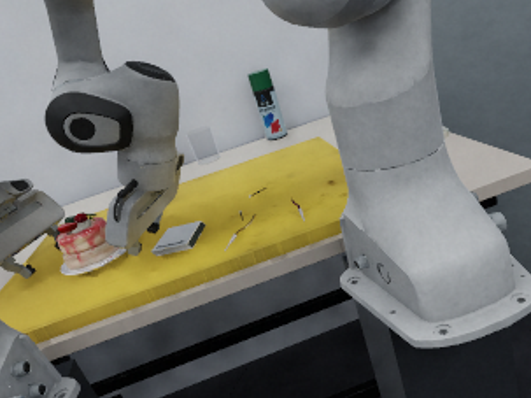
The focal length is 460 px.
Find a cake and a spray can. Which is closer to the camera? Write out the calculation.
Cake: pixel (81, 234), depth ≈ 75.8 cm
Spray can: pixel (274, 125), depth ≈ 133.2 cm
Comparison: 75.8 < 133.2
Closer: cake
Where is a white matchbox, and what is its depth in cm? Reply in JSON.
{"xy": [186, 237], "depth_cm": 76.5}
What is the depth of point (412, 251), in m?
0.426
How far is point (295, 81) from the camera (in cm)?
139.0
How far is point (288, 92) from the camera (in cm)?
139.6
